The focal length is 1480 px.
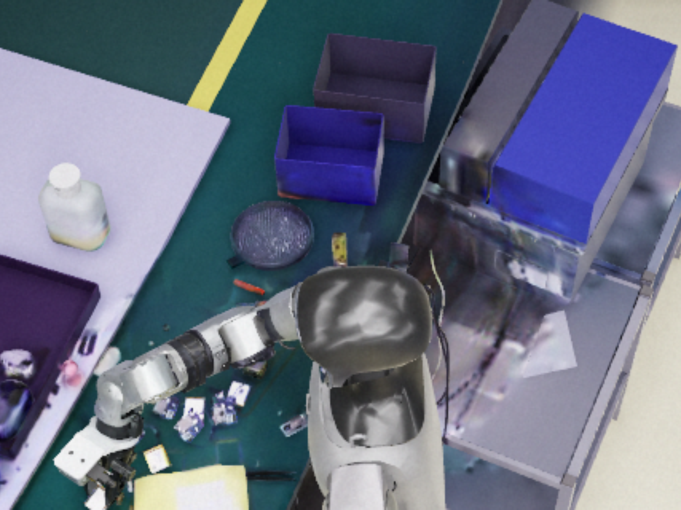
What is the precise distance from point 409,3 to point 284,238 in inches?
20.43

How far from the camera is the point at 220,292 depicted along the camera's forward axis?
6.987 feet

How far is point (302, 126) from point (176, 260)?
28.4cm

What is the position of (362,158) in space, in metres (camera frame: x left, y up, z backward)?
(-0.034, 0.147, -2.261)

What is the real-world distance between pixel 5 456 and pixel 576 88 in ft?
3.495

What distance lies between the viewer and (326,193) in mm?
2202

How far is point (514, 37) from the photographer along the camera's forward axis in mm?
2444

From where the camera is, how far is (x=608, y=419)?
2658 millimetres

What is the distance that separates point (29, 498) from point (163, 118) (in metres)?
0.655

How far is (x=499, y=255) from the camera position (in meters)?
2.454

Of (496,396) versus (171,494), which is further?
(496,396)

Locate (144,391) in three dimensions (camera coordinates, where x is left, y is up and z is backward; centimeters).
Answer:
(23.7, -16.5, -178.8)

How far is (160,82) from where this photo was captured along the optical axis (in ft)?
7.755

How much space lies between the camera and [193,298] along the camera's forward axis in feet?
6.969

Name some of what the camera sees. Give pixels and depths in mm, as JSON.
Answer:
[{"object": "blue bin", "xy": [340, 160], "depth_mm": 2261}, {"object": "round textured disc", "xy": [286, 244], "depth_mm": 2163}, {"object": "blue box", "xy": [544, 168], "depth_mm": 2287}]

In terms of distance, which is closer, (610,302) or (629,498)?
(610,302)

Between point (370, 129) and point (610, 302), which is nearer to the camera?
point (370, 129)

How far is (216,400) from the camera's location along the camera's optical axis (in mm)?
2028
